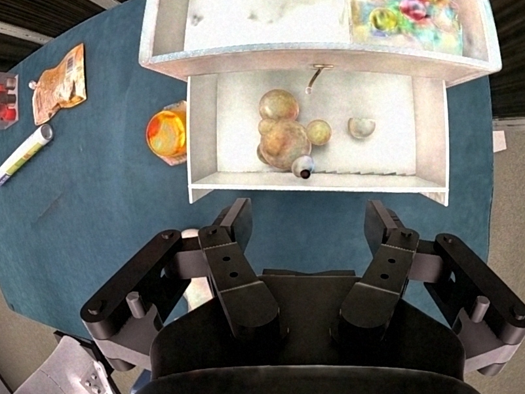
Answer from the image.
Question: From the wrist cam's point of view, where is the spot at pixel <289, 14> relative to the gripper's aim, horizontally and vertically, in cm? Just the number. Count right and down as positive.
Answer: -1.3, -12.3

Question: How far are the tips of the gripper jaws from the small yellow ball located at <377, 16>, in cm? Just the number.
Answer: 12.3

Question: Please report the left/right offset of the small pink ball located at <415, 10> from the gripper. (in cm) Just the number. Count right as positive.
Answer: +6.4

Question: Quick check: fingertips to the small pink ball located at <415, 10>, along the approach axis, how far, in cm? Just the number.
Answer: 2.0

Question: Along the viewing direction, how far away is the spot at pixel <289, 14>, in cm? Just the number.
Answer: 16.0

Question: The spot at pixel <198, 152>, left of the hand or right of it?
Answer: left

